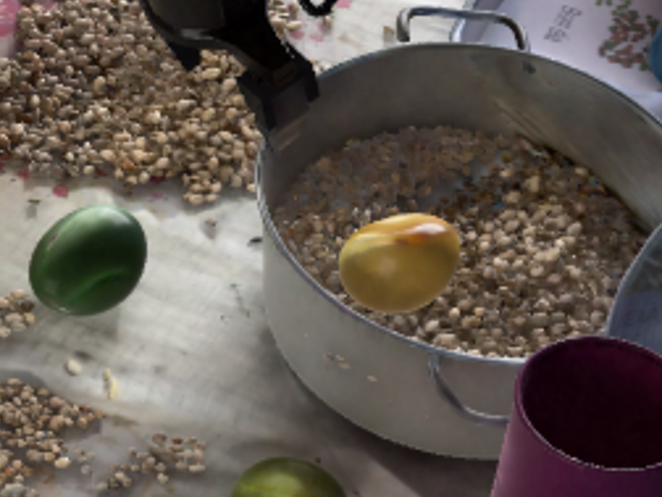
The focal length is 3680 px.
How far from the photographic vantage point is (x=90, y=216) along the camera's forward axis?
2.29m

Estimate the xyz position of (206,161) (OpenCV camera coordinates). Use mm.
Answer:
(-82, -57, 2419)

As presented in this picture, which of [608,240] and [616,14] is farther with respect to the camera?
[616,14]

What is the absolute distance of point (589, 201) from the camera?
235.1 cm

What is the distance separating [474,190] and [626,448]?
36.8 centimetres

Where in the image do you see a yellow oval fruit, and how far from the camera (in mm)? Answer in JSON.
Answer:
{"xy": [408, 253], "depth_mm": 2206}

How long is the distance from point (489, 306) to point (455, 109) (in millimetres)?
170

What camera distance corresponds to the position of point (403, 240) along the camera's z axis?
86.95 inches

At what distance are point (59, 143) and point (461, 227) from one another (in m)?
0.28

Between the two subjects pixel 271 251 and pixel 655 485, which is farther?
pixel 271 251

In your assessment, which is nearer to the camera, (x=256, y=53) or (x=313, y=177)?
(x=256, y=53)

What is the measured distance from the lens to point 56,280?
2.27 metres

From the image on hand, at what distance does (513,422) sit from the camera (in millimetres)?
1971

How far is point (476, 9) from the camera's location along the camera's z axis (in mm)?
2503

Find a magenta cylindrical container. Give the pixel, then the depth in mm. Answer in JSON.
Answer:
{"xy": [566, 445], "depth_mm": 2059}

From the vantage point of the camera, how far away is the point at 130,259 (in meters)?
2.29

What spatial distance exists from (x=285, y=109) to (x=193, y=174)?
24.5 centimetres

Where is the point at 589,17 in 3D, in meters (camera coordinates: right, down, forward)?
(0.180, -0.161, 2.579)

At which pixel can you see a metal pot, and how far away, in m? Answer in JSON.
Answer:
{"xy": [453, 93], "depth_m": 2.386}

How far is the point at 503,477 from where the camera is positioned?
2.00 metres
